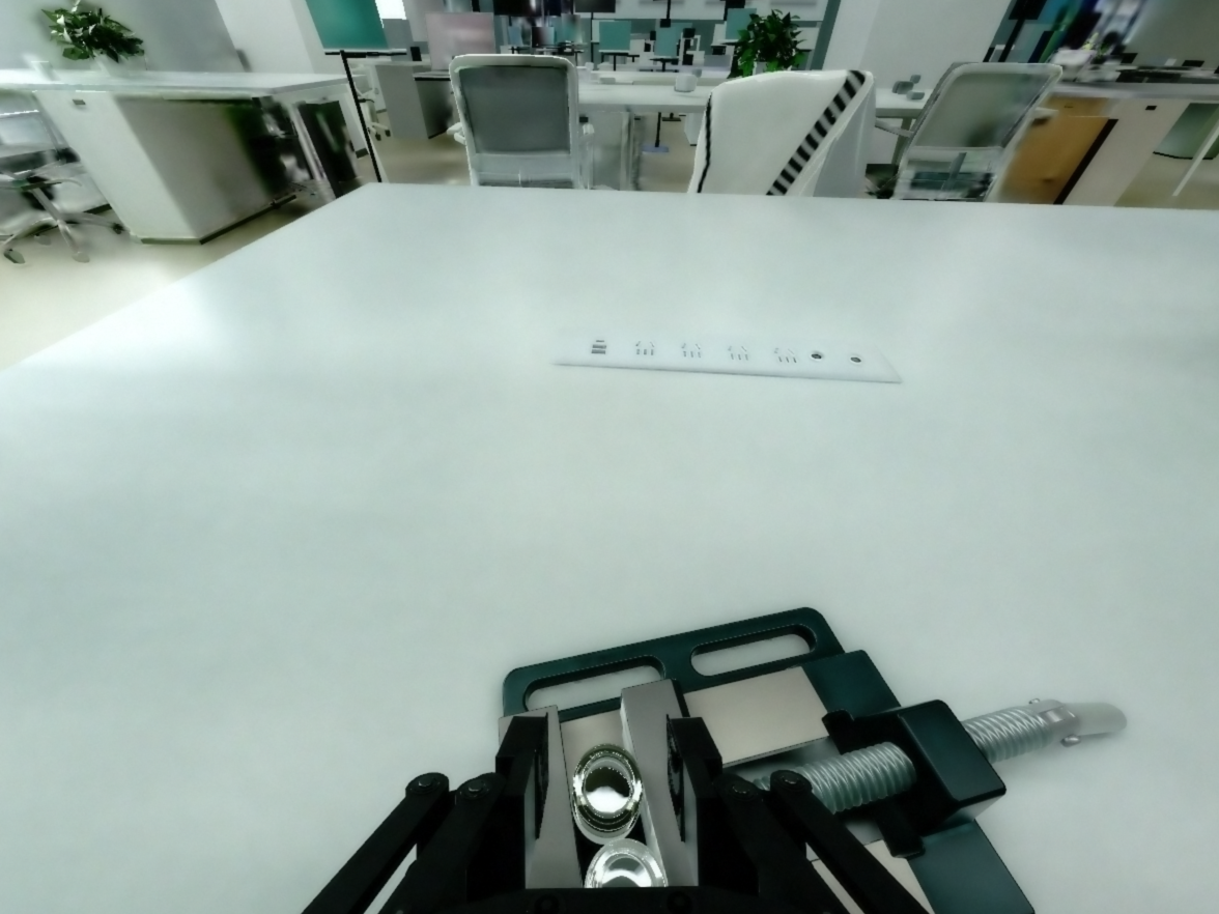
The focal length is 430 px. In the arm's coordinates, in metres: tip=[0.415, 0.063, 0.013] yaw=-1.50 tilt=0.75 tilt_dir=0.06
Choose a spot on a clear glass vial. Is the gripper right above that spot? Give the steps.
Clear glass vial: pixel (614, 813)
Where the gripper would land: (604, 780)
Offset right in the image: about 0.002 m
Offset up in the image: about -0.011 m
Image right, in the arm's axes = (cos(yaw), sin(yaw)) = (cos(-1.50), sin(-1.50)) = (0.071, -0.997)
Image up, in the arm's axes = (-sin(yaw), cos(yaw)) = (0.997, 0.071)
Move = offset right * image right + offset up * image up = 0.002 * (0.071, -0.997) + (-0.011) * (0.997, 0.071) = (-0.011, -0.003) m
Target = tip + move = (0.415, 0.063) + (-0.011, -0.003) = (0.404, 0.060) m
Length of the move = sqrt((-0.011)^2 + (-0.003)^2) = 0.011 m
Lined up (within 0.02 m)? 0.011 < 0.02, so yes
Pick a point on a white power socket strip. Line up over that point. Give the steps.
White power socket strip: pixel (610, 342)
Where the gripper would land: (604, 780)
Offset right in the image: about 0.007 m
Offset up in the image: about 0.342 m
Image right, in the arm's axes = (cos(yaw), sin(yaw)) = (cos(-1.50), sin(-1.50)) = (0.071, -0.997)
Image up, in the arm's axes = (-sin(yaw), cos(yaw)) = (0.997, 0.071)
Move = offset right * image right + offset up * image up = 0.007 * (0.071, -0.997) + 0.342 * (0.997, 0.071) = (0.341, 0.017) m
Target = tip + move = (0.415, 0.063) + (0.341, 0.017) = (0.756, 0.080) m
Length of the move = sqrt(0.341^2 + 0.017^2) = 0.341 m
Lined up before the move (within 0.02 m)? 0.341 >= 0.02, so no
